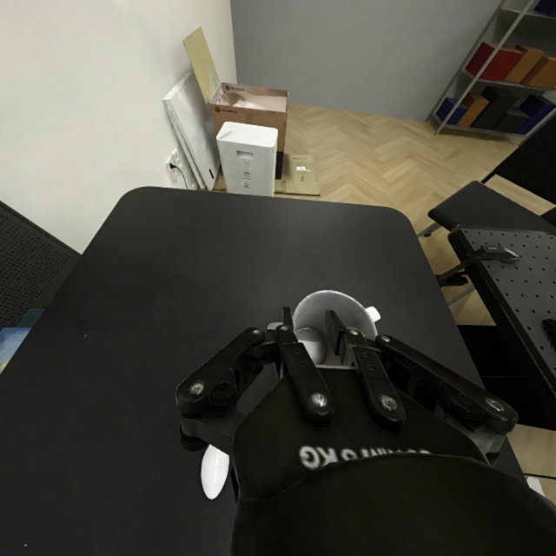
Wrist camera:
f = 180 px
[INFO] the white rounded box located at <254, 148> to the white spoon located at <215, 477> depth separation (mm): 856
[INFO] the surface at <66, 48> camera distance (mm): 590
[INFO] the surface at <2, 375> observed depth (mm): 239
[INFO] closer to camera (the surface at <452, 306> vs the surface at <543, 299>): surface at <543, 299>
